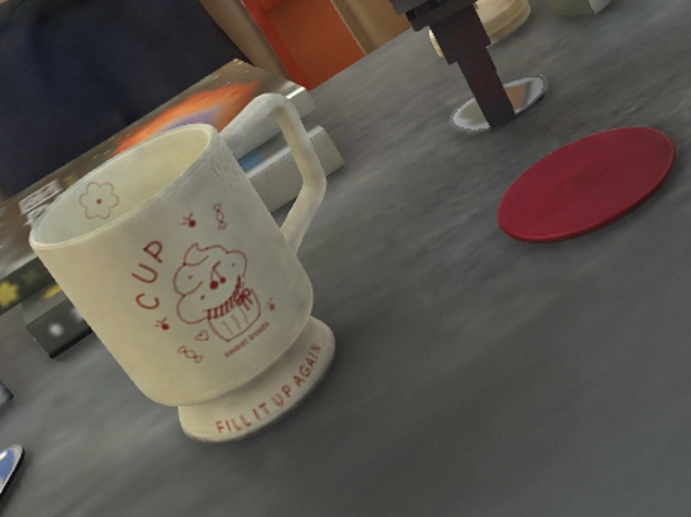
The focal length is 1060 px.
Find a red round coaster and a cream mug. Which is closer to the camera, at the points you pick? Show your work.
Red round coaster: pixel (566, 187), depth ~ 48.7 cm
Cream mug: pixel (120, 236), depth ~ 39.3 cm
Compare the depths: 39.3 < 48.7
Closer to the camera: cream mug
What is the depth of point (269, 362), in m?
0.43
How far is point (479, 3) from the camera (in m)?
0.73
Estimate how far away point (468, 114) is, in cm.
61.1
